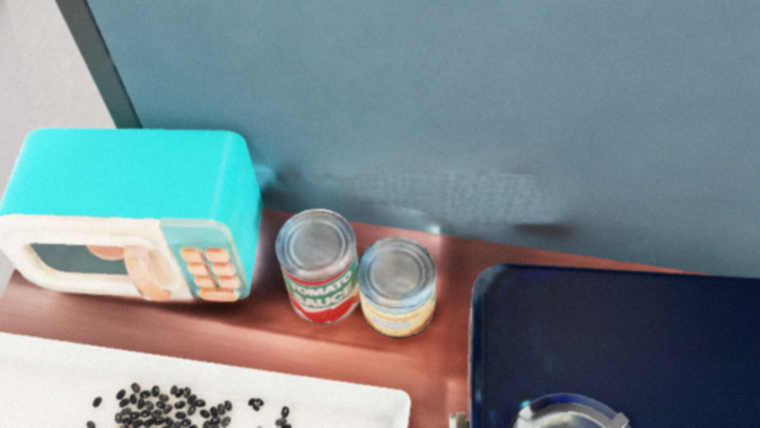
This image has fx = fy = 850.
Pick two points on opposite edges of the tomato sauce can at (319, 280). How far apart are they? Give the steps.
Physical size ≈ 10.4 cm
Opposite edges: (311, 208), (324, 325)
Size in pixels = √((324 − 311)² + (325 − 208)²) = 118 px
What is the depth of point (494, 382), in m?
0.62
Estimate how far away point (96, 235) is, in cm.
67.1
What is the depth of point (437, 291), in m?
0.73
